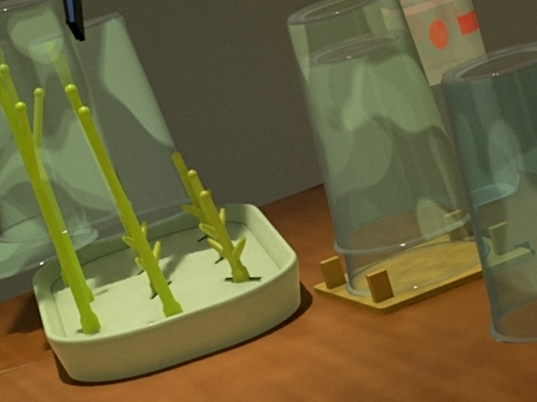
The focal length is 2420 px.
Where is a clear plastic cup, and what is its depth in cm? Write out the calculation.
Location: (359, 40)
Edge pixels: (311, 134), (437, 106)
Size in pixels = √((437 - 311)² + (134 - 106)²) = 129 px
Physical size ≈ 8.0 cm
Distance from the camera = focal length × physical size / size in pixels = 2420 × 8.0 / 129 = 150.1 cm
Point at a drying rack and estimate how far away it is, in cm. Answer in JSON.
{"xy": [234, 293], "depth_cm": 153.5}
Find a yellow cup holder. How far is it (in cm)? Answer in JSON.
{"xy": [383, 292], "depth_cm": 148.6}
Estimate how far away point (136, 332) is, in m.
1.488
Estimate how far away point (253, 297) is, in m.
1.501
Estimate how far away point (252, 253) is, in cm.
163.3
